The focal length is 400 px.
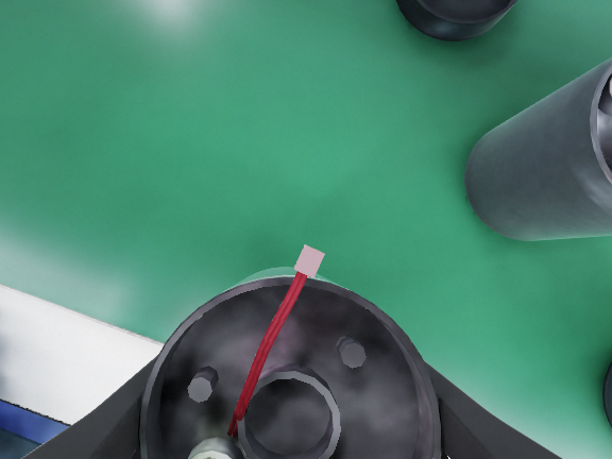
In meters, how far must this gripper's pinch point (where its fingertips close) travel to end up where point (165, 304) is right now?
0.101

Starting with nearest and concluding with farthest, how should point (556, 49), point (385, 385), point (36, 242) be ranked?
1. point (385, 385)
2. point (36, 242)
3. point (556, 49)

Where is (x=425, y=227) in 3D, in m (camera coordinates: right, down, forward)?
(0.058, -0.001, 0.199)

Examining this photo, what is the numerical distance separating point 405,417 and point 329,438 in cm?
1.8

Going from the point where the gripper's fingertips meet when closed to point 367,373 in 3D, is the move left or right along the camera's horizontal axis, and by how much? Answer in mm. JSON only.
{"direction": "right", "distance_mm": 18}

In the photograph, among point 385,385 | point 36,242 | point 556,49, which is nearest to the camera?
point 385,385

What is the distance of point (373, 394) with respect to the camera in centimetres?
8.7

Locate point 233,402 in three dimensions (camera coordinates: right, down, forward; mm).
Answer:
(-16, 37, 85)

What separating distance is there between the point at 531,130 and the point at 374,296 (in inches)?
3.73

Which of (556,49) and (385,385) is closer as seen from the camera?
(385,385)

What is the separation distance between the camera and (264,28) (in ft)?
0.660

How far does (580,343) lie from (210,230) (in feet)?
0.606

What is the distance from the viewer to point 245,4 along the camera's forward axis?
0.201 m

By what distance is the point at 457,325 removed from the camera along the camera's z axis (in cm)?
19.7

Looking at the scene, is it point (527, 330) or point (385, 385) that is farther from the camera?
point (527, 330)

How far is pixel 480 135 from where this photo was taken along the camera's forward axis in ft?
0.671

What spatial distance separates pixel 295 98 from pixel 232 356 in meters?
0.148

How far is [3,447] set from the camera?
17.3 cm

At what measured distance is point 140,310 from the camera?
7.35 inches

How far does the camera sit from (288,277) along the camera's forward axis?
0.079 metres

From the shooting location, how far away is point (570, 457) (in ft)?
0.643

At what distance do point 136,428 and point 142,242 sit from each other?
0.128 metres

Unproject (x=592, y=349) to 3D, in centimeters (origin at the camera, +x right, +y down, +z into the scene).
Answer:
(13.5, 5.7, 20.0)

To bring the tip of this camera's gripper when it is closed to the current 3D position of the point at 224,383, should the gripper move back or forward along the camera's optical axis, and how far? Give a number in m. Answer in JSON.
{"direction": "back", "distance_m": 0.023}

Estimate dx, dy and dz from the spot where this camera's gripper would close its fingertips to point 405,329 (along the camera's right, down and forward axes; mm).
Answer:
(53, 11, 86)

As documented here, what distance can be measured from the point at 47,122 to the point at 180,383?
0.563 ft
